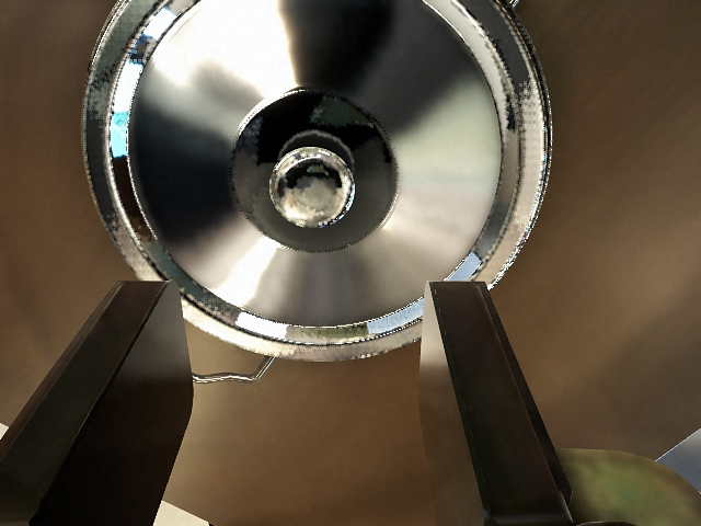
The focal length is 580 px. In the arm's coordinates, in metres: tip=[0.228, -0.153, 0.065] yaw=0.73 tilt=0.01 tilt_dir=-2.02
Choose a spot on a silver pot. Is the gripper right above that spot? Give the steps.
Silver pot: at (518, 23)
Where the gripper would land: (321, 212)
Offset right in the image ≈ 0.038 m
Offset up in the image ≈ 0.035 m
Image right, in the arm's axes = (cos(yaw), sin(yaw)) = (cos(0.73), sin(0.73)) = (0.745, 0.667)
Image up, in the arm's axes = (-sin(yaw), cos(yaw)) = (-0.667, 0.745)
Move = offset right × image right + offset up × image up = 0.038 × (0.745, 0.667) + 0.035 × (-0.667, 0.745) = (0.005, 0.051) m
Target = tip + move = (0.228, -0.153) + (0.005, 0.051) = (0.233, -0.102) m
Length of the move = √(0.005² + 0.051²) = 0.051 m
Lined up (within 0.02 m)? 0.051 ≥ 0.02, so no
